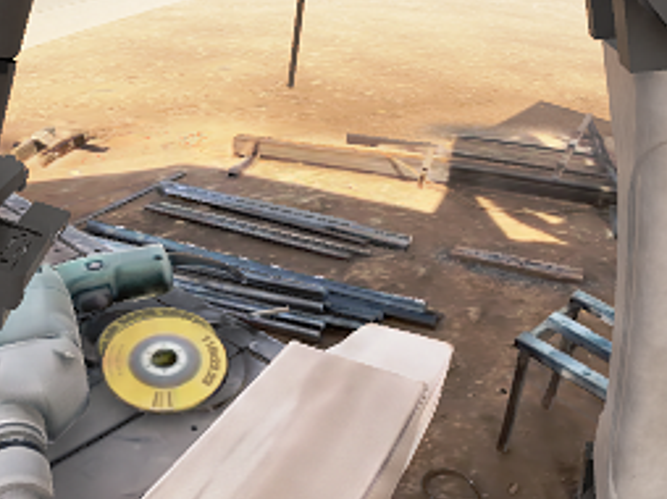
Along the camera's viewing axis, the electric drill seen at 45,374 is 40 cm out.
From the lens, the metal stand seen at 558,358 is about 121 cm away.
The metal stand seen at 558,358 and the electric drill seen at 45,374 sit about 104 cm from each other.
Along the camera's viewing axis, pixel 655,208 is 18 cm out.
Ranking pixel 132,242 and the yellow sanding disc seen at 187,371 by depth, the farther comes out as pixel 132,242.
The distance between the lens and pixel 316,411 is 28 cm.
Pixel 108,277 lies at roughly 54 cm from the camera.
